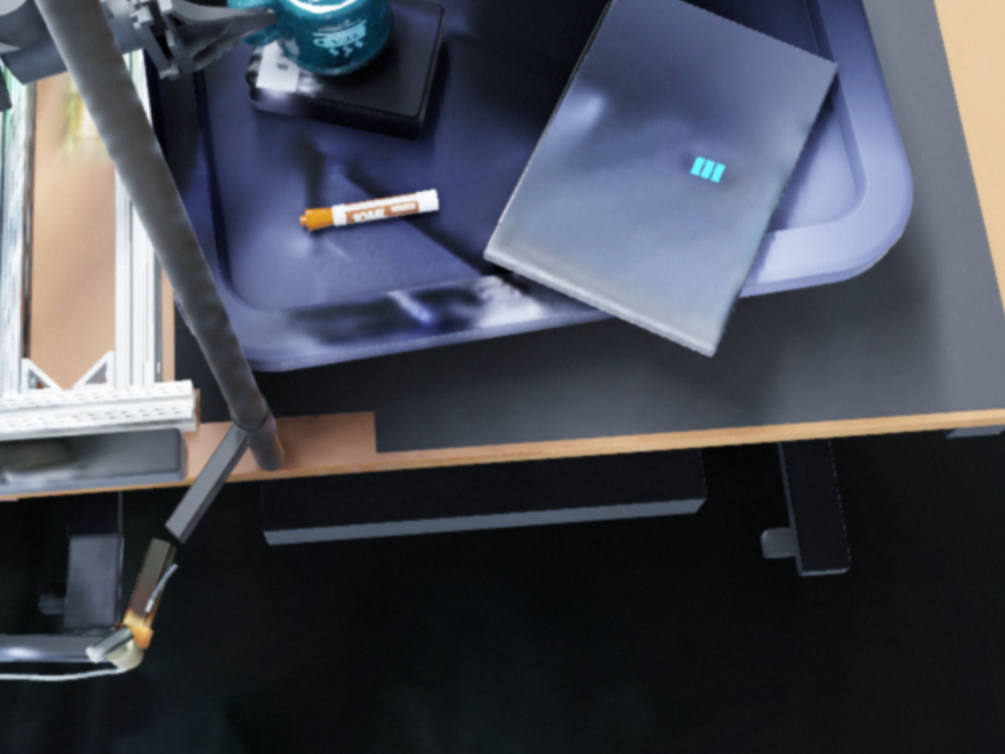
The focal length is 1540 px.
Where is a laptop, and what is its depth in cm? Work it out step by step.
Position in the image: (653, 199)
Opposite edges: (551, 114), (775, 211)
Size in the image = √((775 - 551)² + (211 - 114)²) = 244 px
Physical size ≈ 21.2 cm
Depth = focal length · physical size / size in the image = 1540 · 21.2 / 244 = 133.8 cm
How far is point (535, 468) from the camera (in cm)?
209.5
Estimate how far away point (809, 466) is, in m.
2.23
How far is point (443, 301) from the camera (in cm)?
131.2
